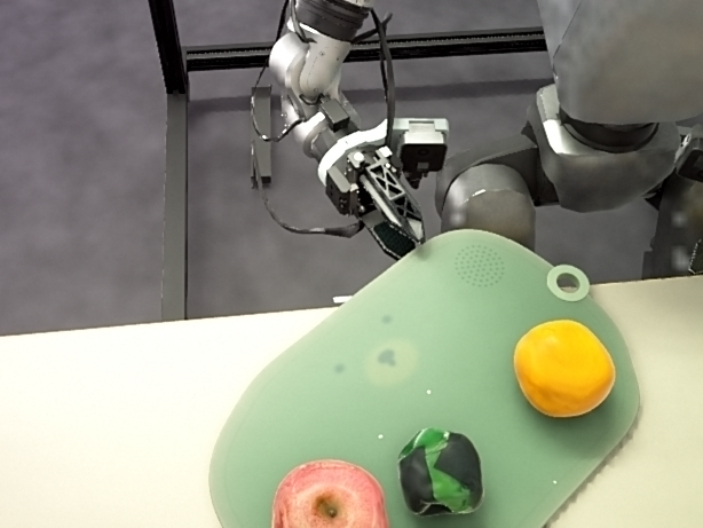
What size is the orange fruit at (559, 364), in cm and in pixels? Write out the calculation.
Real size ≈ 6.5 cm
Endpoints: (535, 327), (590, 410)
Apparent size = √((590 - 535)² + (410 - 327)²) = 100 px
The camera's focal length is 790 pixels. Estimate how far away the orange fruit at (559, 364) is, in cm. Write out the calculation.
Depth = focal length · real size / apparent size = 790 · 6.5 / 100 = 51.4 cm
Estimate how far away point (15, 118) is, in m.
1.804
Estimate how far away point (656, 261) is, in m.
0.864
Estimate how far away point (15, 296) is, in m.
1.540
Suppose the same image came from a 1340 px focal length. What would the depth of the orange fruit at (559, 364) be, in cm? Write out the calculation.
Depth = focal length · real size / apparent size = 1340 · 6.5 / 100 = 87.1 cm
